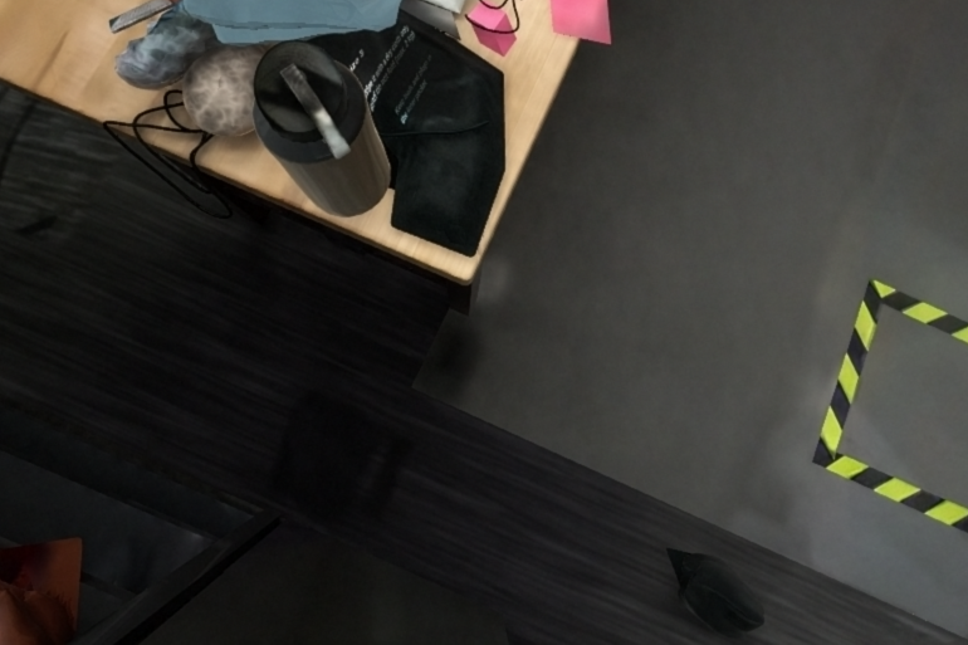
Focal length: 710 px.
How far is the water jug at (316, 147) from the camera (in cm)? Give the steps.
Physical span ≈ 8.3 cm
Endpoints: (287, 173), (368, 104)
Span in the image = √((368 - 287)² + (173 - 104)²) = 106 px
Distance from the camera = focal length · physical span / span in the image = 710 · 8.3 / 106 = 55.6 cm
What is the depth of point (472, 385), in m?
1.630
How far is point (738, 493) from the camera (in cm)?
166.5
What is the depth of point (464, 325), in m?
1.653
